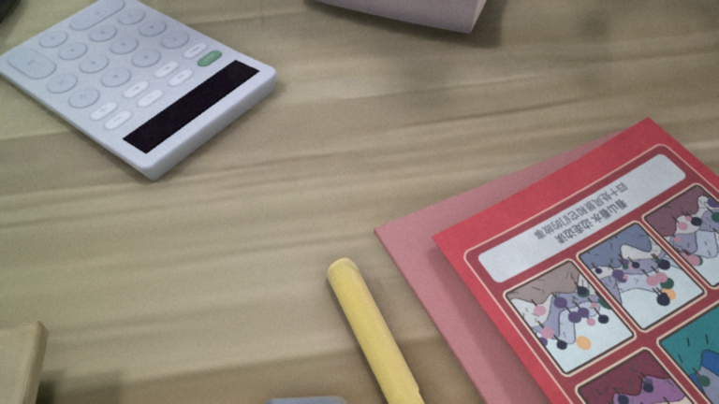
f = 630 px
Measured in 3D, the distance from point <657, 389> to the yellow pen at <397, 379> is 8.8cm.
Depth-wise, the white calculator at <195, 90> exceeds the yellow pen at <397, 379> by 9.9cm.
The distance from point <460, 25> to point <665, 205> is 15.0cm.
